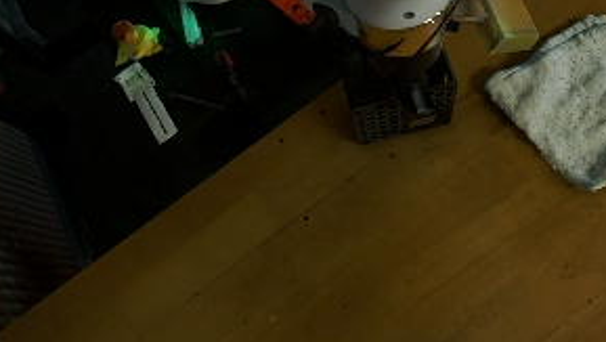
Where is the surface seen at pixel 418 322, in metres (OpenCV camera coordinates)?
(0.148, 0.193, 0.635)

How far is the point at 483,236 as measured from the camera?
648 millimetres

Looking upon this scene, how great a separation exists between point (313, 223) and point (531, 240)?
0.29 meters

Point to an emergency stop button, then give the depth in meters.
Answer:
(124, 32), 0.819 meters

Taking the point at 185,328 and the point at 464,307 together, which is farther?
the point at 185,328

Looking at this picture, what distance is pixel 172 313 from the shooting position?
0.71 meters

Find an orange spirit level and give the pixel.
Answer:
[311, 24]

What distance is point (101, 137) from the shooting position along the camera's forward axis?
6.142 feet

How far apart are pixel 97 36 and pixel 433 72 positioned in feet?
2.44

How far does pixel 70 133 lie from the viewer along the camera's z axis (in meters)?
1.91

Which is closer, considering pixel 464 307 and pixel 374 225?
pixel 464 307

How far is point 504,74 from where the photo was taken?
679 mm

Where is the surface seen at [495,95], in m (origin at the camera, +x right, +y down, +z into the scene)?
(0.275, -0.111, 0.680)

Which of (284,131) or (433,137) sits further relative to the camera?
(284,131)

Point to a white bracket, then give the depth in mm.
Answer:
(128, 78), 902 mm

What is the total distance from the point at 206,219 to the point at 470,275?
0.39m

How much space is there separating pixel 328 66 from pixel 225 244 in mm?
451

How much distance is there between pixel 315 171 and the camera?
2.370 ft

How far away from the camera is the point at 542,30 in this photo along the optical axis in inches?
27.98

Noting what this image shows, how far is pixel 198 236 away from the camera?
73.2 centimetres
